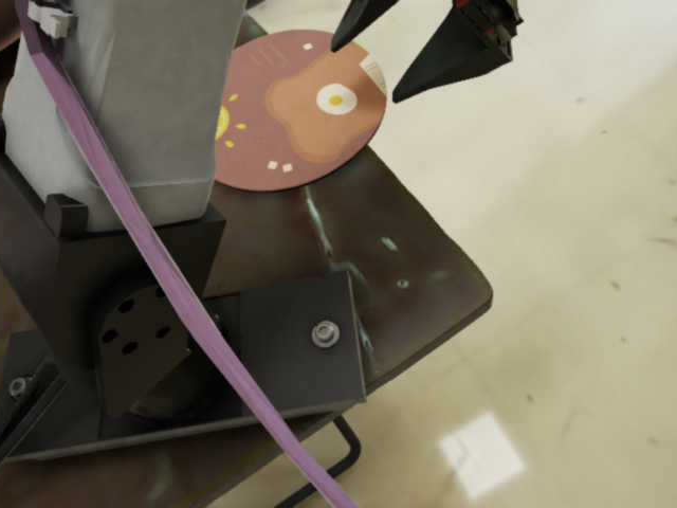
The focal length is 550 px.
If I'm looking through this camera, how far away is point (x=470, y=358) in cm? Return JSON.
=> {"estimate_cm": 101.5}
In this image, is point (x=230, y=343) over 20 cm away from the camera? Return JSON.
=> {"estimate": true}
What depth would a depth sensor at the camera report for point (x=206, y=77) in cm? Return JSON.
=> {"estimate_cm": 18.1}
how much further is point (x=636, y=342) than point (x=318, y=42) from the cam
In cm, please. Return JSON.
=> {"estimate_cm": 52.0}
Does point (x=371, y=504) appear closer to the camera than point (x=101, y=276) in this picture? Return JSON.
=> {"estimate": false}
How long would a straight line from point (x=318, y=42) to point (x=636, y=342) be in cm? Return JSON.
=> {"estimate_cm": 82.2}
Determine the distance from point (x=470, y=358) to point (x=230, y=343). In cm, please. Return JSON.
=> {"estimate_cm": 78.1}
